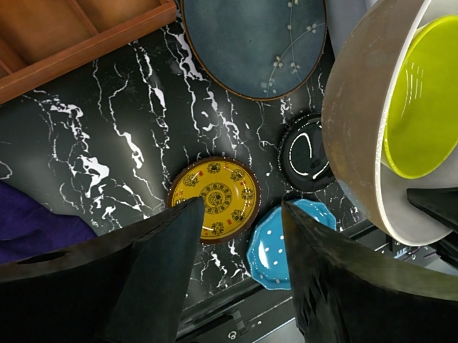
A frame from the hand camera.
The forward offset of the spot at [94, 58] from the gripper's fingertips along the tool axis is 8.1 in.
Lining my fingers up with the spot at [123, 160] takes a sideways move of 7.2 in to the left.
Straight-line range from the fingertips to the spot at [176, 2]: 11.8 in.
